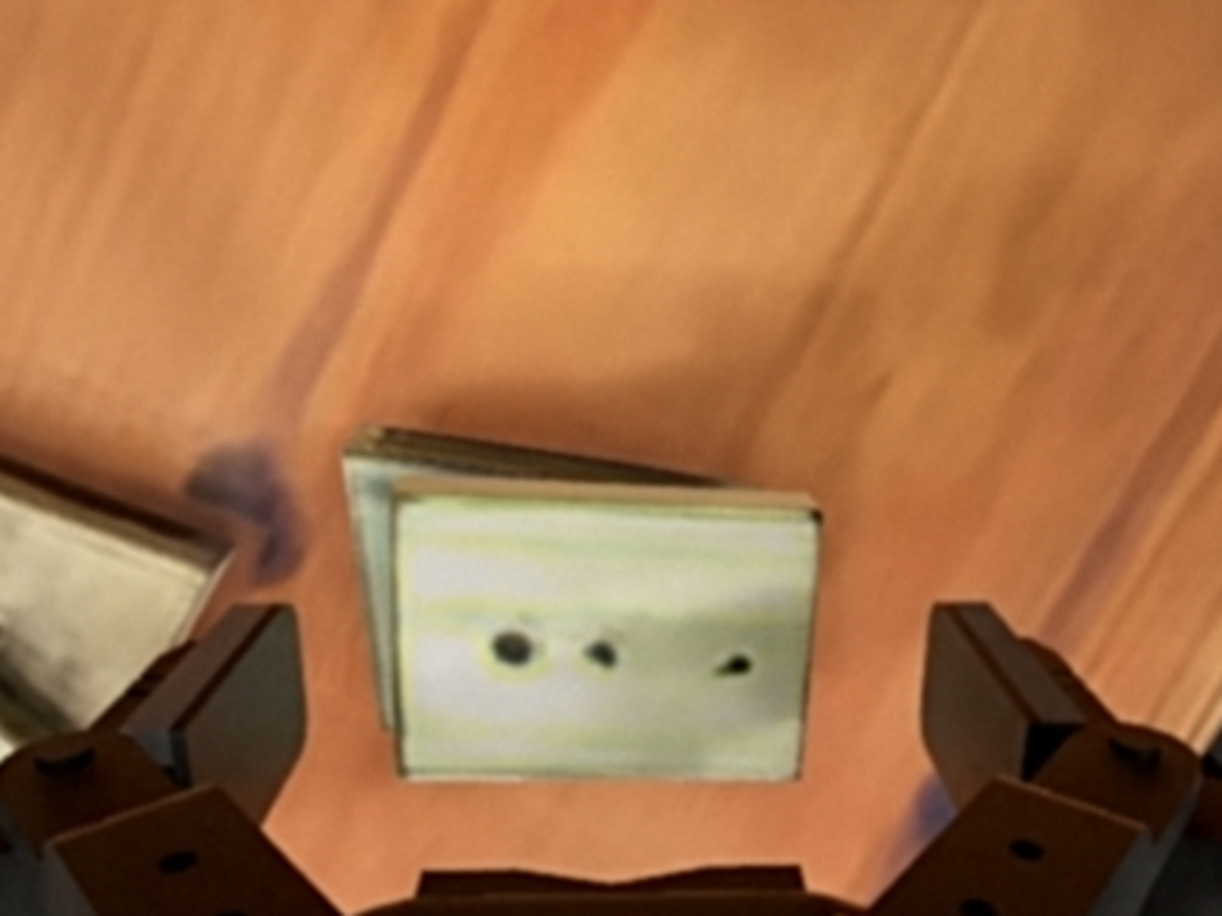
**Could a parallel gripper set to 1 inch close around the small pale wooden block at column 478, row 591? Return a boolean.**
False

**I'd like the distance from the camera to the small pale wooden block at column 478, row 591. Use inches.**
6.4 inches, roughly.

